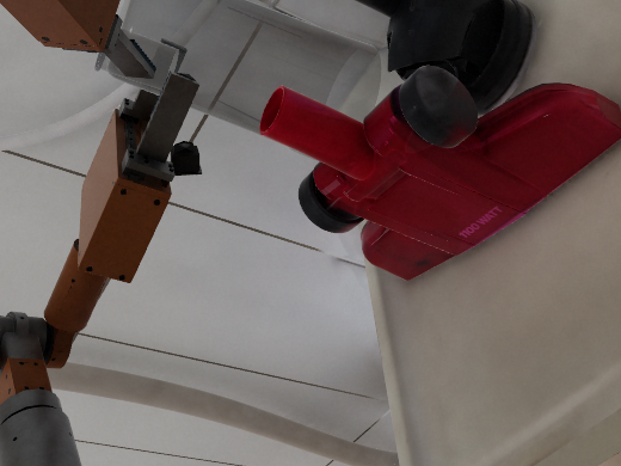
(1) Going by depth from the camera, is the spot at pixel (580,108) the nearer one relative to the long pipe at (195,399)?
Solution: yep
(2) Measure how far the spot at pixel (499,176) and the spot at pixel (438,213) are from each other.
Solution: approximately 56 mm
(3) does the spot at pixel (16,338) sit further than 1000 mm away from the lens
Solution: nope
